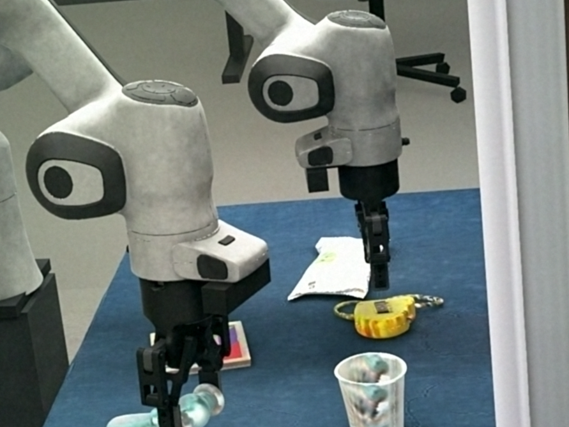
(1) What depth would a depth sensor at the camera report for the yellow tape measure located at (390,321)? (Unit: feet) Round it.
Solution: 6 feet
(2) Distance of the tangram puzzle tray located at (245,358) from the lens? (Unit: feet) Round it.
Solution: 6 feet
(3) Judge whether the spot at pixel (402,220) lies more than 5 feet away from the camera. Answer yes or no.
Solution: yes
